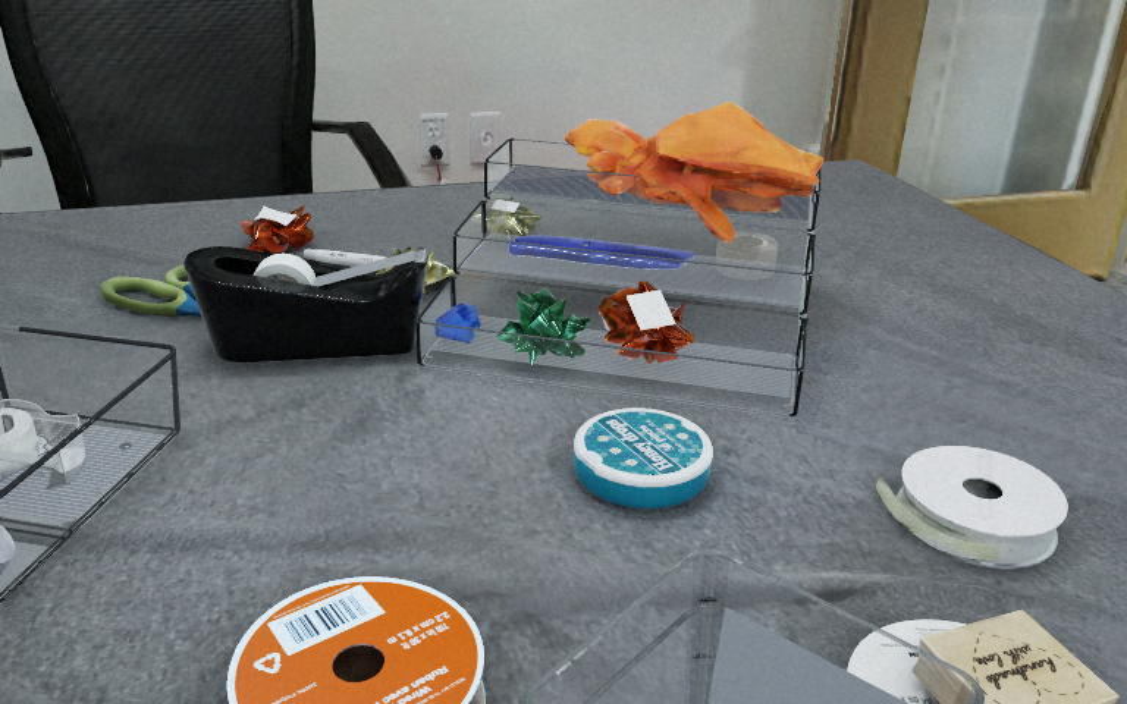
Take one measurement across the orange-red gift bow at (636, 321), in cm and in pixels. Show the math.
True span ≈ 5.3 cm
Endpoints: (607, 329), (683, 310)
Span in the image = √((683 − 607)² + (329 − 310)²) = 78 px
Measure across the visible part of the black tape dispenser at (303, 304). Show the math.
True span ≈ 14.5 cm
Endpoints: (198, 304), (421, 304)
Span in the image = 421 − 198 = 223 px
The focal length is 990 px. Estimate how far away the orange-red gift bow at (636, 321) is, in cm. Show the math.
Distance from the camera = focal length × true span / span in the image = 990 × 5.3 / 78 = 67.3 cm
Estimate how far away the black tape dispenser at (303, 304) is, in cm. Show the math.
Distance from the camera = focal length × true span / span in the image = 990 × 14.5 / 223 = 64.4 cm
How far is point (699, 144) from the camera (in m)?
0.731
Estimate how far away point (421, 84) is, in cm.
215.4
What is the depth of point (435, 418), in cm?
61.1
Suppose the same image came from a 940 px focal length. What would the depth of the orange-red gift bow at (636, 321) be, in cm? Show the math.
Distance from the camera = focal length × true span / span in the image = 940 × 5.3 / 78 = 63.9 cm
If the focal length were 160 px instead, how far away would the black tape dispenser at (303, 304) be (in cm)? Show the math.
Distance from the camera = focal length × true span / span in the image = 160 × 14.5 / 223 = 10.4 cm
